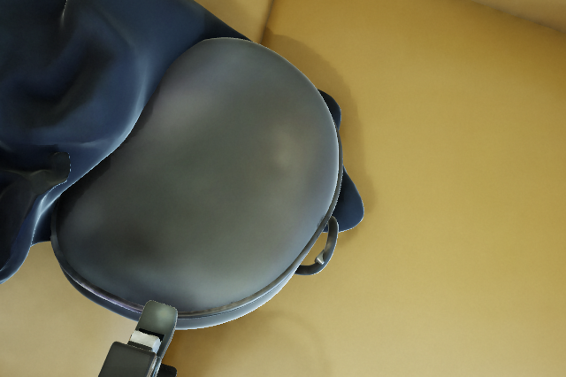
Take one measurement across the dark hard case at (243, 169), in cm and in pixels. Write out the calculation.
True size ≈ 22.9 cm
Endpoints: (120, 315), (314, 86)
Size in pixels = √((314 - 120)² + (315 - 86)²) = 300 px
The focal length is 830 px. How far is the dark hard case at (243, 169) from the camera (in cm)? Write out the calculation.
Depth = focal length × true size / size in pixels = 830 × 22.9 / 300 = 63.4 cm
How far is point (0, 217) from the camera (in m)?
0.555
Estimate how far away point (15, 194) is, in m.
0.555
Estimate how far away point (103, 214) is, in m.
0.602
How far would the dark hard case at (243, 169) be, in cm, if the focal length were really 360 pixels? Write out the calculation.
Depth = focal length × true size / size in pixels = 360 × 22.9 / 300 = 27.5 cm
